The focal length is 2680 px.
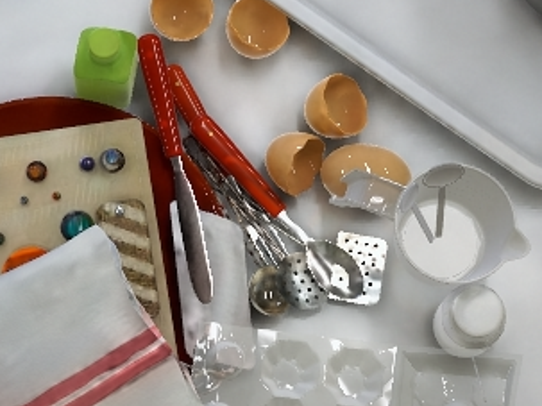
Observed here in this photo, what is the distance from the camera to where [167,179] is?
187.7cm

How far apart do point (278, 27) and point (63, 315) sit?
0.27 meters

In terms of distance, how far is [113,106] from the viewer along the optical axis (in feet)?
6.19

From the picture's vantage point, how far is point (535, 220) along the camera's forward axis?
190.3cm

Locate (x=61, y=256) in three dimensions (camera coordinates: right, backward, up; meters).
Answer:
(-0.139, -1.780, -0.036)

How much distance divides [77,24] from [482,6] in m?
0.29

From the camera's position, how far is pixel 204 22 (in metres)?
1.89

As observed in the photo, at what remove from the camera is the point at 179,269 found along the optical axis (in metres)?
1.85

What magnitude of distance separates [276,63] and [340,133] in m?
0.08

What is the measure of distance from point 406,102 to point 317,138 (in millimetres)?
83

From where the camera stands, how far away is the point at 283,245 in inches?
74.22

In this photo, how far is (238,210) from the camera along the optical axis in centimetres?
187.8

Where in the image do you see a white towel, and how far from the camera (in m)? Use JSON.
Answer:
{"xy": [16, 358], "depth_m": 1.783}

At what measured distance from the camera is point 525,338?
1888mm

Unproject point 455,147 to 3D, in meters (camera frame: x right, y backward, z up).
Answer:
(0.131, -1.908, 0.039)

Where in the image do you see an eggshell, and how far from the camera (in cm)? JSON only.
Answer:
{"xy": [179, 0], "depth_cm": 190.7}
